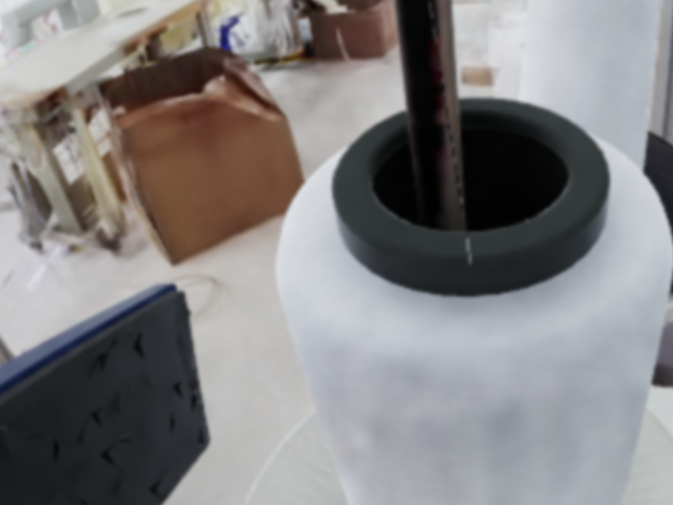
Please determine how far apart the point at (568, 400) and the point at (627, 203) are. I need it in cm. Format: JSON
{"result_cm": 2.2}

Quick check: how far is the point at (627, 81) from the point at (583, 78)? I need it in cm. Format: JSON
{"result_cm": 1.4}

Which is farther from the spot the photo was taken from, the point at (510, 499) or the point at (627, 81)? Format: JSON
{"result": "point at (627, 81)"}

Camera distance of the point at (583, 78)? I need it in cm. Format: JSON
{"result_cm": 16.6}

